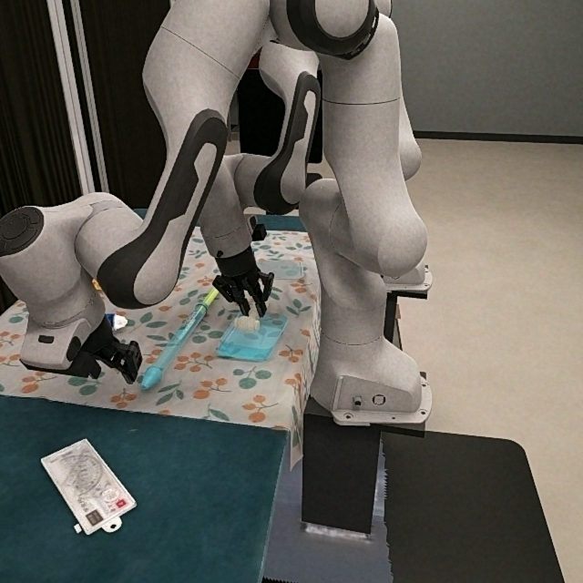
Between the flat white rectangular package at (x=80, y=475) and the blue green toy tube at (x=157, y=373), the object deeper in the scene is the blue green toy tube.
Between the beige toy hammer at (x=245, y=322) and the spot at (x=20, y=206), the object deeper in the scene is the spot at (x=20, y=206).
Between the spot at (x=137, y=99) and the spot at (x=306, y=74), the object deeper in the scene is the spot at (x=137, y=99).
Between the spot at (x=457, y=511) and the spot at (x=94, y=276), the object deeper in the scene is the spot at (x=457, y=511).
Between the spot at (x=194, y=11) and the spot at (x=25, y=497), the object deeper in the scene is the spot at (x=25, y=497).
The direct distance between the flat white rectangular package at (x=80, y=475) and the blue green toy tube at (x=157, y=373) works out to 0.247 m.
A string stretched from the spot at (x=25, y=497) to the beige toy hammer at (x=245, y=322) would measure 0.485 m.
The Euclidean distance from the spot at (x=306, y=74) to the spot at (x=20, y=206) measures 1.179 m.
